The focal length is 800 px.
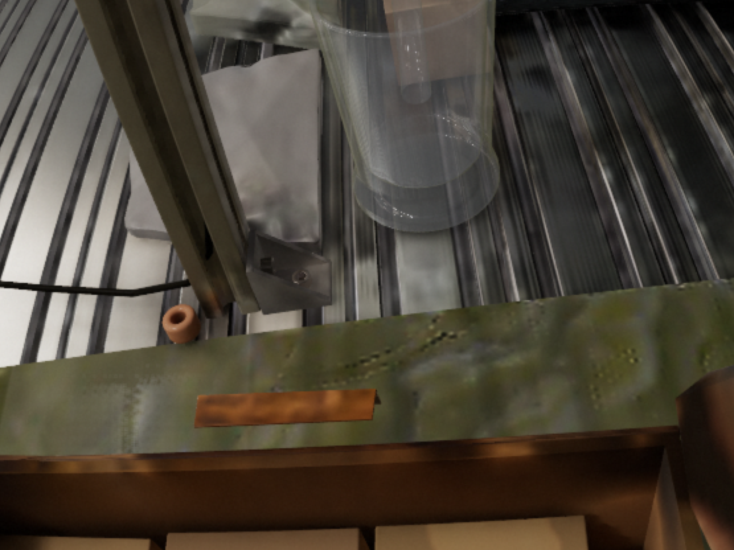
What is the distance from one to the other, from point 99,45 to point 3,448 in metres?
0.21

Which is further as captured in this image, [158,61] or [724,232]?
[724,232]

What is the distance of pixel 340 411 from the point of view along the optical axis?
18.9 centimetres

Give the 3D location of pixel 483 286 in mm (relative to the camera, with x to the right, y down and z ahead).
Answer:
(57, 5, 392)

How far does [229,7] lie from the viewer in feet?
1.86

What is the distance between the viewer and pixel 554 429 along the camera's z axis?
0.33 metres

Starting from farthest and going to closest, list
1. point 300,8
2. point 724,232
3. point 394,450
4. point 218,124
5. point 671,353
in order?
point 300,8
point 218,124
point 724,232
point 671,353
point 394,450

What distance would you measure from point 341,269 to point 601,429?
158 mm

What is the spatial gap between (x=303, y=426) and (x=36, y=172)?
296 millimetres

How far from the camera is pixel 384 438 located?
34.4 cm

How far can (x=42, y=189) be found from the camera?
0.51m

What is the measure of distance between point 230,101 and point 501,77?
17.9 centimetres

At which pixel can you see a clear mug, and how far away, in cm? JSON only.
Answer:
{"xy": [397, 66], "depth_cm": 33.9}

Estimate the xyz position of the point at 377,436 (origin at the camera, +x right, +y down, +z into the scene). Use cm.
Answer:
(0.4, 7.1, 34.5)

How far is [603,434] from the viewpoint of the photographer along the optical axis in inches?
6.86

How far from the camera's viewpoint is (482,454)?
177 millimetres

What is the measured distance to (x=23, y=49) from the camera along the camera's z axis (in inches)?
25.49

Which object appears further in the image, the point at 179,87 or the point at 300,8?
the point at 300,8
